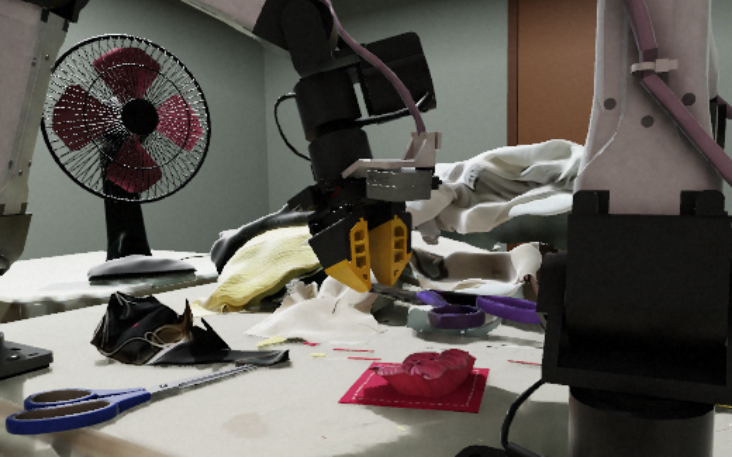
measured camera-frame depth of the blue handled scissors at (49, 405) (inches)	18.9
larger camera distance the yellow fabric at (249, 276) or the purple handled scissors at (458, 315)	yellow fabric
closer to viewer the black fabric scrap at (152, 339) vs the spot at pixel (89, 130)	black fabric scrap at (152, 339)
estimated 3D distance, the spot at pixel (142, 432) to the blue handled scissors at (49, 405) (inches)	3.4
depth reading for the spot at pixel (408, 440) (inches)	16.6
